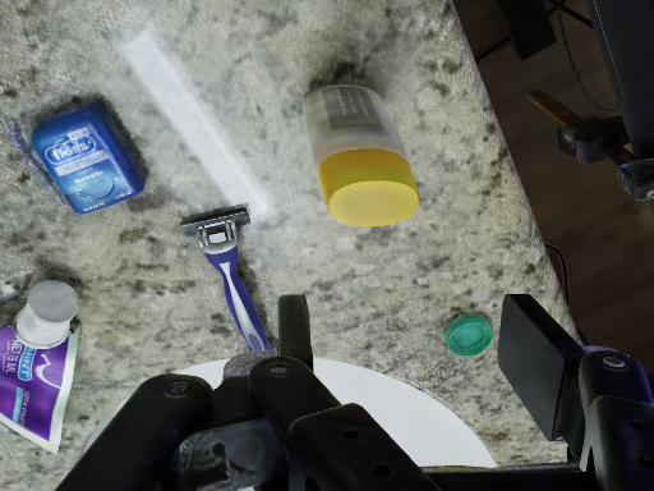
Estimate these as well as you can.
[request] Does reaching the blue dental floss box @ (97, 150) mean moving the hand left or right?
[reply] left
[request] How far are you from the small bottle @ (364, 114)? Measure from the fingertips.
[reply] 13.9 cm
[request] How far forward along the gripper's axis does the blue dental floss box sit relative to the gripper's fingertips?
[reply] 16.9 cm
[request] Gripper-frame vertical error to the blue dental floss box?
[reply] up: 1.7 cm
[request] From the wrist camera view, is the purple razor on the gripper's left side? (Y/N)
[reply] Y
[request] How far are you from pixel (289, 31)? Measure from the fingertips.
[reply] 19.1 cm
[request] Relative to the TCP, is pixel (41, 310) off to the right? (Y/N)
[reply] N
